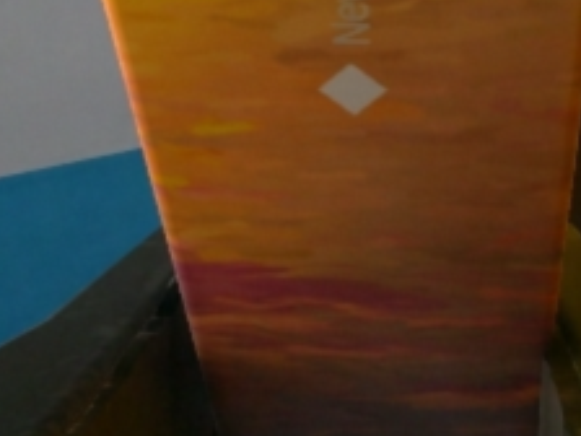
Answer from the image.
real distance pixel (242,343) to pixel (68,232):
23.5 centimeters
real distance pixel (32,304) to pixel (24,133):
40.8 centimeters
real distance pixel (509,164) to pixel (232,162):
1.6 centimeters
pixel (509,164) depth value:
8.9 centimeters
